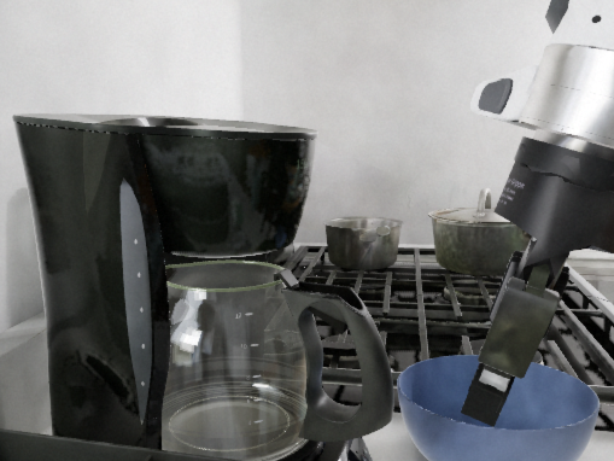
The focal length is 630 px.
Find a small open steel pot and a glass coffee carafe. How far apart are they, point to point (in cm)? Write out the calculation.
Small open steel pot: pixel (357, 239), depth ≈ 114.6 cm
Glass coffee carafe: pixel (267, 354), depth ≈ 44.4 cm
Difference in the image plane ≈ 21.1 cm
Depth difference = 114.6 - 44.4 = 70.2 cm
Straight-line distance = √(difference in the image plane² + depth difference²) = √(21.1² + 70.2²) = 73.3 cm
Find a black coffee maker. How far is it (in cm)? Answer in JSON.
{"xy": [106, 385], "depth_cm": 48.6}
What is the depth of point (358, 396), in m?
0.721
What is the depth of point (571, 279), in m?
1.075
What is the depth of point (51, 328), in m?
0.484
